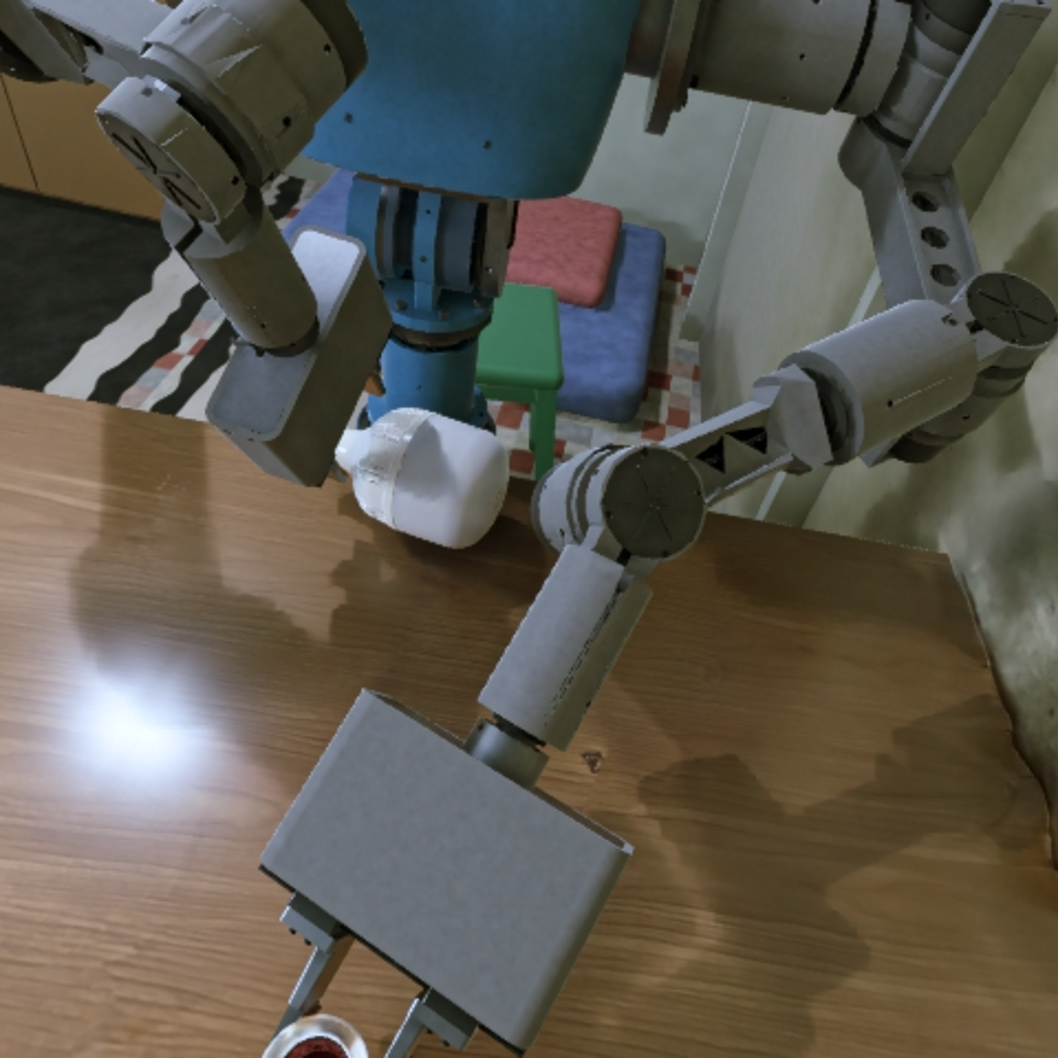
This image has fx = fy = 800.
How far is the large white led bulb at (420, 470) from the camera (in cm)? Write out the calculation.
Physical size: about 9.3 cm
Edge pixels: (400, 531), (440, 414)
Size in pixels = sqrt((440 - 400)^2 + (531 - 414)^2) = 124 px
Distance from the camera = focal length * physical size / size in pixels = 800 * 9.3 / 124 = 60.0 cm
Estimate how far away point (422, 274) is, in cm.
73.3
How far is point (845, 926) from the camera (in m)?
0.483
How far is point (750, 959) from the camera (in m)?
0.462
